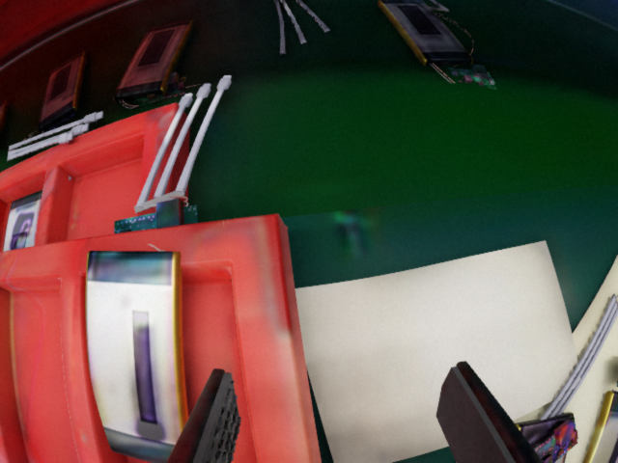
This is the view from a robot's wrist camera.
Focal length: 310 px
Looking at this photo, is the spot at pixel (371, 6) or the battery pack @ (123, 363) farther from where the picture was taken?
The spot at pixel (371, 6)
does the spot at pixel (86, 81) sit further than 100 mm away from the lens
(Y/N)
Y
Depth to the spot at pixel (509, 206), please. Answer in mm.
About 195 mm
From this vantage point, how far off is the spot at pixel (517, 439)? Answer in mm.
About 52 mm
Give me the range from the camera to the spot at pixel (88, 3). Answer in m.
About 0.301 m
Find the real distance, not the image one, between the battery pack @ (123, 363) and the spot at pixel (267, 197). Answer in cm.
About 13.3 cm
